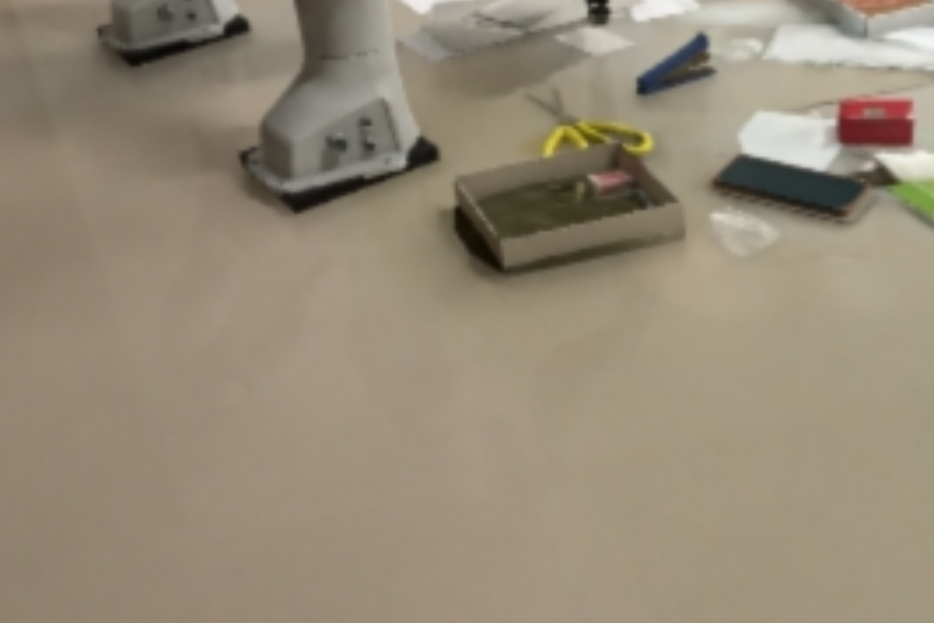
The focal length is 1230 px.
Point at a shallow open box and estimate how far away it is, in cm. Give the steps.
Pixel: (596, 225)
Edge pixels: (455, 232), (667, 186)
Apparent span = √((667 - 455)² + (232 - 186)²) = 217 px
Actual span ≈ 24.2 cm
Depth = focal length × actual span / apparent span = 1230 × 24.2 / 217 = 137.2 cm
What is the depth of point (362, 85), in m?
1.483
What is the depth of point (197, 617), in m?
0.968
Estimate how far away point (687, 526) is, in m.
0.993
